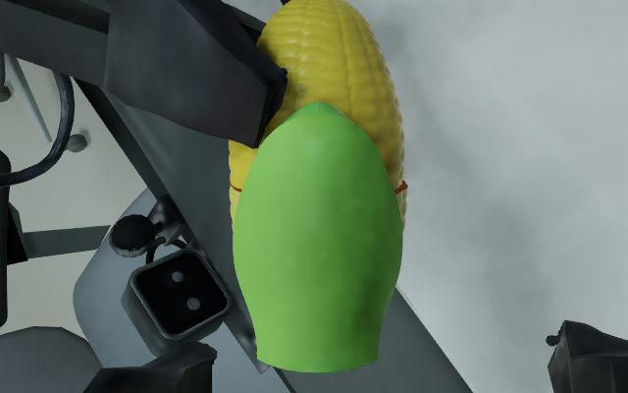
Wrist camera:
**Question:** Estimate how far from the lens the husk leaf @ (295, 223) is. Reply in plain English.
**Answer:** Seen from the camera, the husk leaf @ (295, 223) lies at a depth of 10.3 cm.

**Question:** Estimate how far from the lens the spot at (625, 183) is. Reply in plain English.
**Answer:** Seen from the camera, the spot at (625, 183) lies at a depth of 18.7 cm.

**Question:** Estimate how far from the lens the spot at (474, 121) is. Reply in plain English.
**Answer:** Seen from the camera, the spot at (474, 121) lies at a depth of 21.1 cm.

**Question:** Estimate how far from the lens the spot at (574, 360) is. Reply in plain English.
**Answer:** Seen from the camera, the spot at (574, 360) lies at a depth of 7.9 cm.

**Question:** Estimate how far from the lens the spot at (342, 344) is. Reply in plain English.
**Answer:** Seen from the camera, the spot at (342, 344) lies at a depth of 11.4 cm.

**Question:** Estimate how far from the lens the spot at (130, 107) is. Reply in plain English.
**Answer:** Seen from the camera, the spot at (130, 107) lies at a depth of 33.4 cm.

